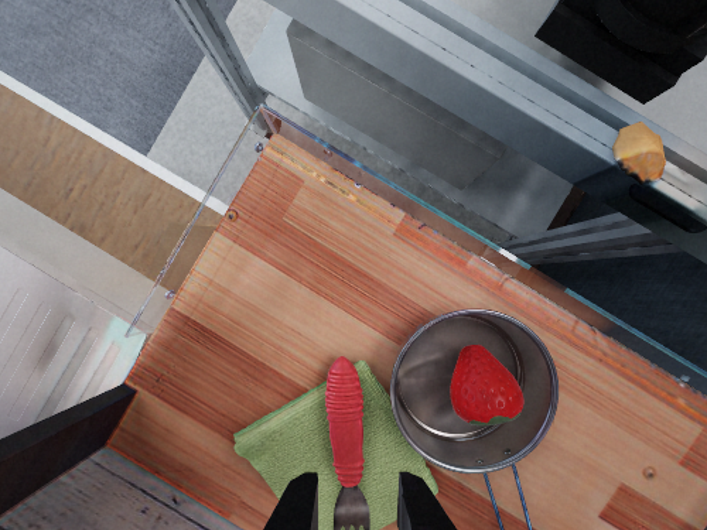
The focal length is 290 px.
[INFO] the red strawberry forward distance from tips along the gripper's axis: 4 centimeters
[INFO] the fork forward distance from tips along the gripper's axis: 5 centimeters
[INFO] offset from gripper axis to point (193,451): left by 11 centimeters, then down by 3 centimeters
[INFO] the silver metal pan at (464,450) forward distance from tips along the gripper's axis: 6 centimeters
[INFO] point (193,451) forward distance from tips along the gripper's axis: 8 centimeters
